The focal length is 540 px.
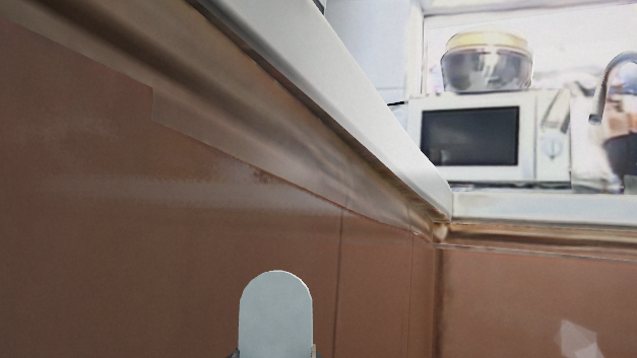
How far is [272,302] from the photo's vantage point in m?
0.095

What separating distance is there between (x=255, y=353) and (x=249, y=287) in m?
0.011

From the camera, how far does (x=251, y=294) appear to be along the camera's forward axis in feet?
0.313

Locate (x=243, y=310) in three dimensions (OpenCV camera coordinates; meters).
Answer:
(-0.013, 0.023, 0.095)

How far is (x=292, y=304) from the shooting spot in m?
0.095

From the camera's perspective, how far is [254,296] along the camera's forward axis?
95 millimetres

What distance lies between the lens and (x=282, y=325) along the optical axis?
94 mm

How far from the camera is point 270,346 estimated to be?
9.3cm

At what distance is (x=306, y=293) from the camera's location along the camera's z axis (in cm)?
9.5

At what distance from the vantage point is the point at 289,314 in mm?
94

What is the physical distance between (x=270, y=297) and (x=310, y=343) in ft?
0.034

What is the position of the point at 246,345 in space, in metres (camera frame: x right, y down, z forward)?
(-0.012, 0.029, 0.093)

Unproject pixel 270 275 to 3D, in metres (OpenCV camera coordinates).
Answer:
(-0.008, 0.017, 0.096)

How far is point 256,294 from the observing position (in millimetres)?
95
